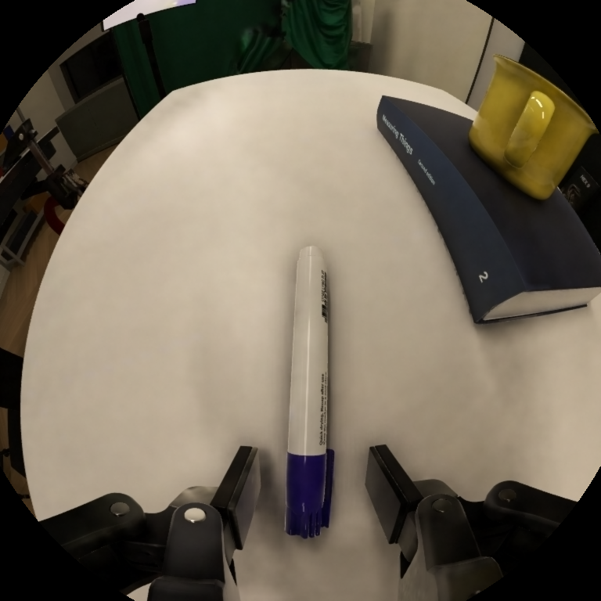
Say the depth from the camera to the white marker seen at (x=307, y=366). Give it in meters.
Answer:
0.088 m
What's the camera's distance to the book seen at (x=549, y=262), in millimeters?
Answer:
79 mm
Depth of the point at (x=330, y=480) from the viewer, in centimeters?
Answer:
7.6 cm
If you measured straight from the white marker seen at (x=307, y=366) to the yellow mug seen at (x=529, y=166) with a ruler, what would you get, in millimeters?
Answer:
190 mm
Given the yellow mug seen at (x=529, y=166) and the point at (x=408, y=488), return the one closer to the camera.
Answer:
the point at (x=408, y=488)
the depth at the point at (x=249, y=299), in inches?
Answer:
4.6 in
